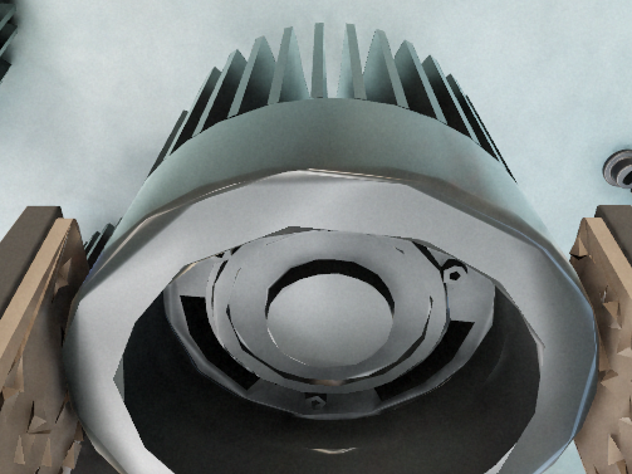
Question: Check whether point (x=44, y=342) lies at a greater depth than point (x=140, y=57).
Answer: no

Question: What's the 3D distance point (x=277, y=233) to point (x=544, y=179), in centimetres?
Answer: Point (x=277, y=233) and point (x=544, y=179) are 12.0 cm apart.

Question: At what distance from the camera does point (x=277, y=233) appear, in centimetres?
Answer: The range from the camera to point (x=277, y=233) is 6.4 cm.

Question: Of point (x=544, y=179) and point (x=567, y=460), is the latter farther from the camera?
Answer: yes

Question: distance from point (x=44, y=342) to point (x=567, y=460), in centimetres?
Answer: The vector from point (x=44, y=342) to point (x=567, y=460) has a length of 20.6 cm.

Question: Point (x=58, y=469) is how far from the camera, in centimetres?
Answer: Seen from the camera, point (x=58, y=469) lies at a depth of 7.7 cm.

